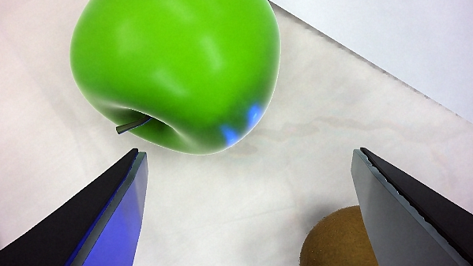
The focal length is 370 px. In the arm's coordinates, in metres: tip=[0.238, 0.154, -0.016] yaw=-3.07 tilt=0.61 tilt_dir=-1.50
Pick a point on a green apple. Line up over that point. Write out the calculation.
Green apple: at (152, 71)
Where the gripper would land: (234, 153)
Error right in the picture ≈ -0.026 m
Error up in the picture ≈ 0.027 m
Picture right, in the arm's axes = (cos(yaw), sin(yaw)) = (cos(-3.07), sin(-3.07)) = (-0.997, -0.072)
Picture up, in the arm's axes = (-sin(yaw), cos(yaw)) = (0.072, -0.997)
Move = error right × picture right + error up × picture up = -0.026 × (-0.997, -0.072) + 0.027 × (0.072, -0.997) = (0.028, -0.025) m
Target = tip + move = (0.238, 0.154) + (0.028, -0.025) = (0.266, 0.129) m
Distance to move = √(0.028² + (-0.025)²) = 0.038 m
Lined up already (within 0.02 m)? 0.038 ≥ 0.02, so no
